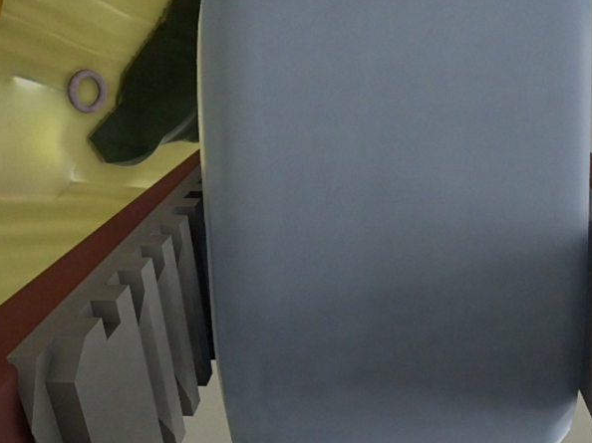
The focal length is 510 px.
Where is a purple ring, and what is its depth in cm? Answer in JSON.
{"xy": [78, 105], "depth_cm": 46.2}
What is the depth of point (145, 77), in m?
0.510
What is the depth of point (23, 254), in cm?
43.2
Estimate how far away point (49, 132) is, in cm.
44.4
